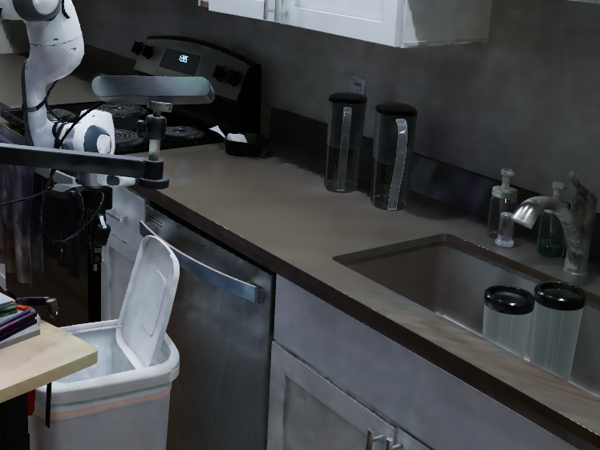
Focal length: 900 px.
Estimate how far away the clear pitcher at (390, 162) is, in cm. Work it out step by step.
True span ≈ 28.1 cm
Endpoints: (386, 210), (397, 102)
Span in pixels = √((397 - 386)² + (210 - 102)²) = 109 px
Distance from the camera = focal length · true span / span in pixels = 900 · 28.1 / 109 = 232.0 cm
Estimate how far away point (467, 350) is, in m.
1.590
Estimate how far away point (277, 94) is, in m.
3.088
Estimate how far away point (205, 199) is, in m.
2.385
